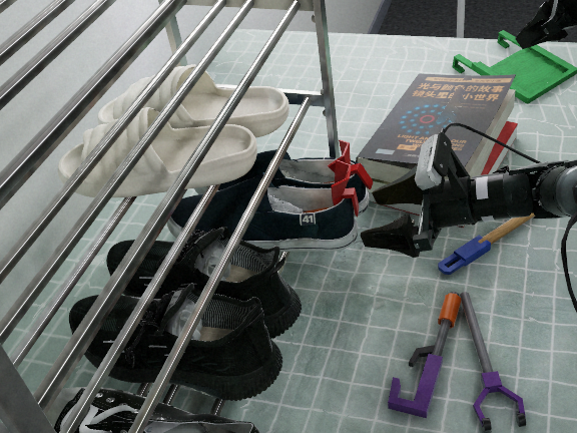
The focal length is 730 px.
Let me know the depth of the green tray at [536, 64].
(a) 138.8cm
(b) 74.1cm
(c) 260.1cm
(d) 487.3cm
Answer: a
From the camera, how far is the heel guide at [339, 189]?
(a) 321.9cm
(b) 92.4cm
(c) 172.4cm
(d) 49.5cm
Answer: b
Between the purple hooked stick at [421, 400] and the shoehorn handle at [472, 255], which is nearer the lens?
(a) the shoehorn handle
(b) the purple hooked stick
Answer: b
